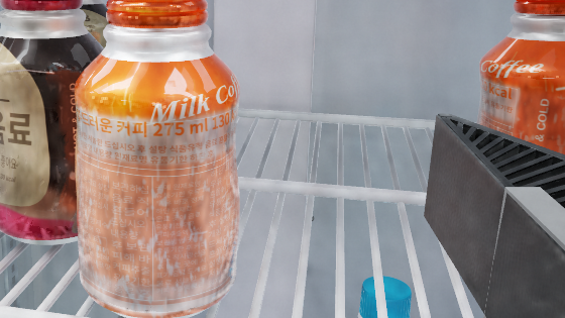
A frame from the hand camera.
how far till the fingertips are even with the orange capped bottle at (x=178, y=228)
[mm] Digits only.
52
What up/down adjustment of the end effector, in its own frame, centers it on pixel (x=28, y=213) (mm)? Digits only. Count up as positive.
-82
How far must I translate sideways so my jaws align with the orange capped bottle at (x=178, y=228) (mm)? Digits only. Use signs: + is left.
9
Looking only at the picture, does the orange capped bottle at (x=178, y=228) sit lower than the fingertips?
Yes.
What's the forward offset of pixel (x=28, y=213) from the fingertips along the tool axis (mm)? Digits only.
111
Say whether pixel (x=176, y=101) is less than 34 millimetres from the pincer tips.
No.
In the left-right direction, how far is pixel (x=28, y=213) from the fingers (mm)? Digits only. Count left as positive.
80
